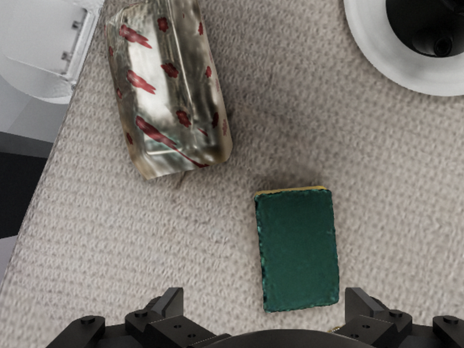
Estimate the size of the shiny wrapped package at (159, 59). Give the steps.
Physical span ≈ 13.5 cm
Edges: (145, 0), (186, 170)
Span in pixels = sqrt((186 - 145)^2 + (170 - 0)^2) = 175 px
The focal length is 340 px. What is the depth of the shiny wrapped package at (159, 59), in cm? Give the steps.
Distance from the camera = focal length * physical span / span in pixels = 340 * 13.5 / 175 = 26.2 cm
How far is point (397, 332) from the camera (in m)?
0.12
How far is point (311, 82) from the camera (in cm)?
29.9
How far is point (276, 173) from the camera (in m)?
0.30
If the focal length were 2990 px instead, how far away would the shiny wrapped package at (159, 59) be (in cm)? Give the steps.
Distance from the camera = focal length * physical span / span in pixels = 2990 * 13.5 / 175 = 230.7 cm
